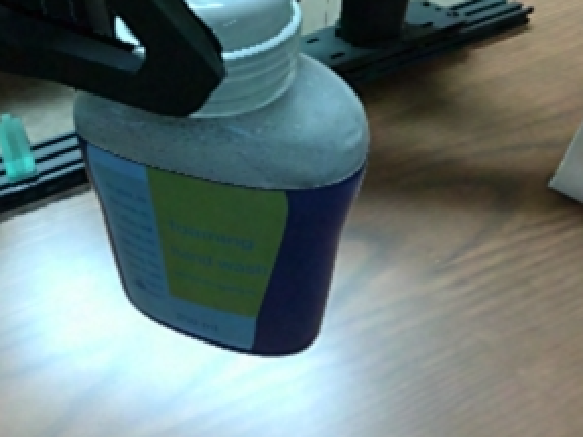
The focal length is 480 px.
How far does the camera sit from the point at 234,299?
0.149 metres

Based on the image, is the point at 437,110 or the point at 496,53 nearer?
the point at 437,110

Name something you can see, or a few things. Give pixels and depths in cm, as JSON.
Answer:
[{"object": "pump bottle", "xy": [240, 196], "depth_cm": 11.5}]

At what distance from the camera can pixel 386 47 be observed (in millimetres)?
487

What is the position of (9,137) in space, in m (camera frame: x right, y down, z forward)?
(-0.246, -0.070, 0.369)

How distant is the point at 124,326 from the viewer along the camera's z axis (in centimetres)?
29.6

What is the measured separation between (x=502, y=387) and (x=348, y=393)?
0.081m

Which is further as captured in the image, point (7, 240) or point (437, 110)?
point (437, 110)

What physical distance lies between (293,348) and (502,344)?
182 millimetres

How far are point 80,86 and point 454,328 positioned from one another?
0.910 feet

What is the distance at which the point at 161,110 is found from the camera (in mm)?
95

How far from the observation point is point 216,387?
276 millimetres

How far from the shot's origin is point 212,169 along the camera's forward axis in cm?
11.0

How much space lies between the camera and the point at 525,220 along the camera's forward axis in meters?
0.385

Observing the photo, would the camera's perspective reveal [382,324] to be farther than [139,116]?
Yes

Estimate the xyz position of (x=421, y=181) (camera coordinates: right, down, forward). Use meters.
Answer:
(0.094, -0.030, 0.409)

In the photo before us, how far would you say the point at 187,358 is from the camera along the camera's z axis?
28.6 cm

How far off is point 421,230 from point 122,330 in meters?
0.220
